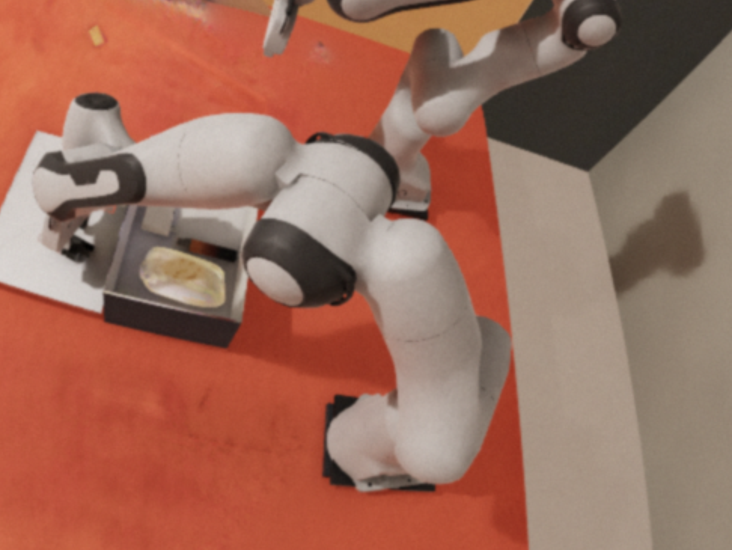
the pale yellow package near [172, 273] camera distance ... 40 inches
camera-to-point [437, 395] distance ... 27 inches
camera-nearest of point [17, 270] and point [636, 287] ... point [17, 270]
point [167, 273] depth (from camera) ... 40 inches
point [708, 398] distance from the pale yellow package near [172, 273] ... 66 inches
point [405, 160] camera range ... 48 inches
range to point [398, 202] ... 53 inches
